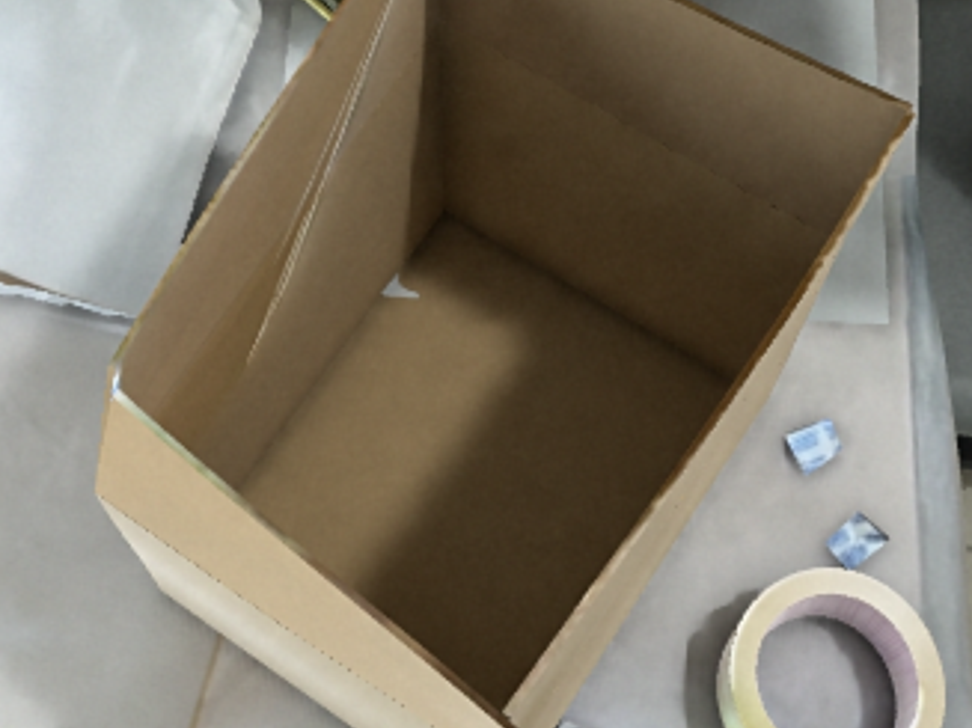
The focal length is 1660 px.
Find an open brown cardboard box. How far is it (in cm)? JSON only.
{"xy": [640, 236], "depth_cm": 86.4}
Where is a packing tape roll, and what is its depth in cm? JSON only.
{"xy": [922, 667], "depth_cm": 82.1}
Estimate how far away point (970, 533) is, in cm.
166.9
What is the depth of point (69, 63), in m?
1.05
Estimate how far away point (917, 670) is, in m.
0.82
